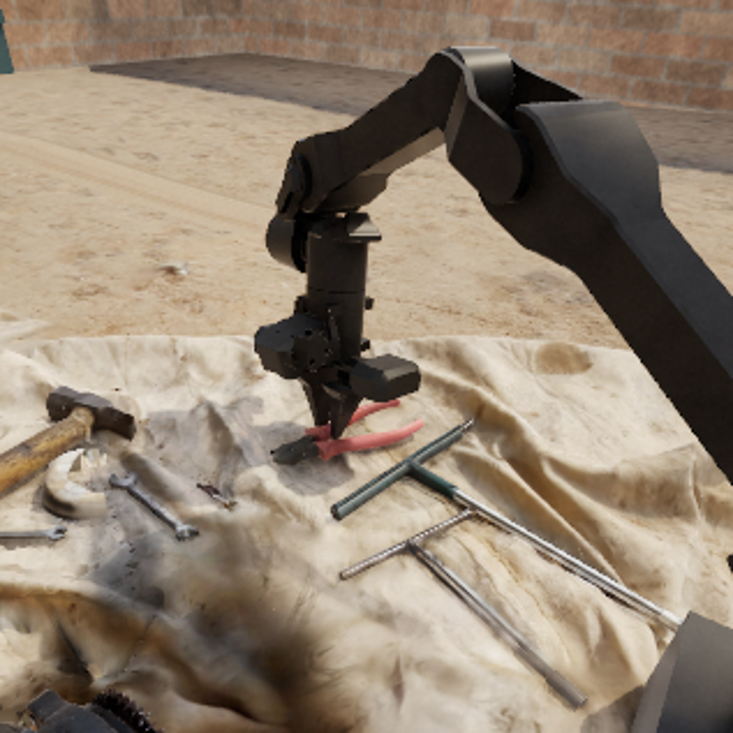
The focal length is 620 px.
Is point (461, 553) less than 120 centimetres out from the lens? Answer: yes
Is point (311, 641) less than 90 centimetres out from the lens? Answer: yes
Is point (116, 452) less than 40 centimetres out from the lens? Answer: no
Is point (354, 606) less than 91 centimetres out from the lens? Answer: yes
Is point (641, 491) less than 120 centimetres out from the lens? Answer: yes
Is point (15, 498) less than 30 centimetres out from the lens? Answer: no
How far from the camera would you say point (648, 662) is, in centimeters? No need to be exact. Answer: 42 centimetres
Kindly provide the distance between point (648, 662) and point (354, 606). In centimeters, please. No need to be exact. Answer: 22 centimetres
